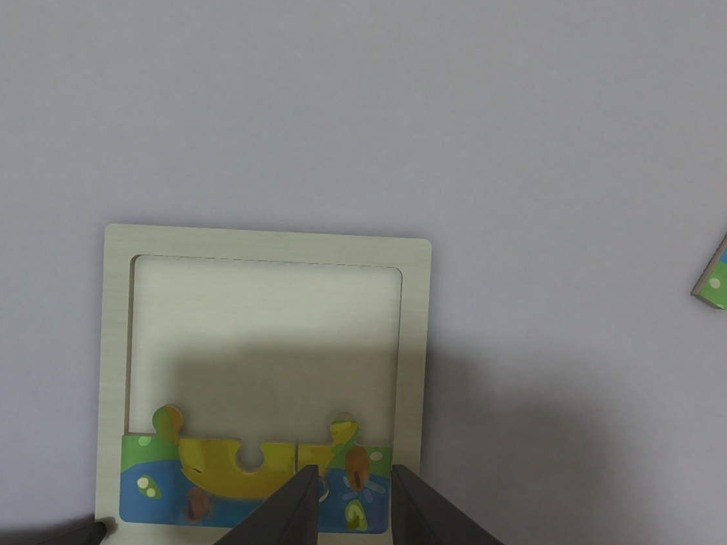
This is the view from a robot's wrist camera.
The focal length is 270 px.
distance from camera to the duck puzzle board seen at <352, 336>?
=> 89 mm
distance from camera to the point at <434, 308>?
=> 94 mm
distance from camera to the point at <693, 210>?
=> 100 mm
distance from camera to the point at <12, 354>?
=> 85 mm
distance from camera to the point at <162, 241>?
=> 85 mm
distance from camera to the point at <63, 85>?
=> 91 mm
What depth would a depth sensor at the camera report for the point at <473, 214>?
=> 96 mm
